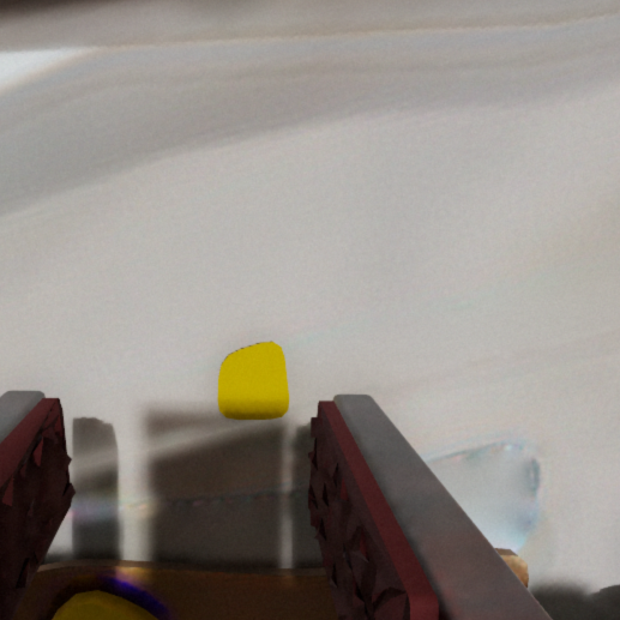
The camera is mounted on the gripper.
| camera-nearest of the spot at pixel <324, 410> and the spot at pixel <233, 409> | the spot at pixel <324, 410> |
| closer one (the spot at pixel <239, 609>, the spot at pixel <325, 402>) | the spot at pixel <325, 402> |
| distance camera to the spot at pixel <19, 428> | 0.06 m |
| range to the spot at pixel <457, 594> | 0.03 m |
